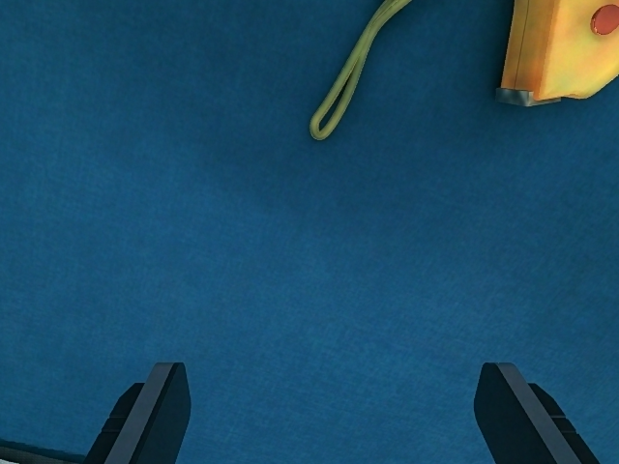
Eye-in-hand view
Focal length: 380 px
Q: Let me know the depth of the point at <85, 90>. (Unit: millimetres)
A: That's 166 mm.
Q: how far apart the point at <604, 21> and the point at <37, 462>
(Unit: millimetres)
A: Around 379 mm, point to point.
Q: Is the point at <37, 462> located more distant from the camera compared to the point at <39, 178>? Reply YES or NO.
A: YES
